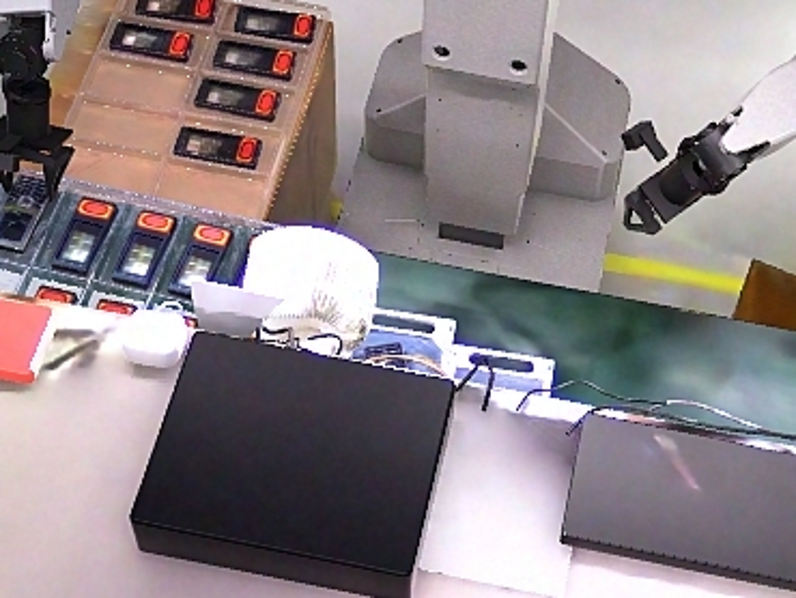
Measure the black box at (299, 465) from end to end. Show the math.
Physical span: about 27.6 cm
Opposite edges: (157, 437), (434, 492)
Span in pixels = sqrt((434 - 157)^2 + (492 - 437)^2) = 282 px
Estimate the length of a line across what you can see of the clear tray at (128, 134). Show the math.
Physical span: about 34.2 cm
Opposite edges: (88, 67), (298, 115)
Span in pixels = sqrt((298 - 88)^2 + (115 - 67)^2) = 215 px
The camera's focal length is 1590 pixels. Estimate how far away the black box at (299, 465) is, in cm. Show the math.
Distance = focal length * physical span / span in pixels = 1590 * 27.6 / 282 = 155.6 cm
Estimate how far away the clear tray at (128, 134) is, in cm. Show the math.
Distance = focal length * physical span / span in pixels = 1590 * 34.2 / 215 = 252.9 cm
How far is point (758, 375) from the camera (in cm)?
222.3
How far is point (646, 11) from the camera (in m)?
3.648
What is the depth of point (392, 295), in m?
2.250
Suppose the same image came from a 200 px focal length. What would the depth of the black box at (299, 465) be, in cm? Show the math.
Distance = focal length * physical span / span in pixels = 200 * 27.6 / 282 = 19.6 cm
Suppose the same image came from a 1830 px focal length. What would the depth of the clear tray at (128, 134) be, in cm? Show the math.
Distance = focal length * physical span / span in pixels = 1830 * 34.2 / 215 = 291.1 cm
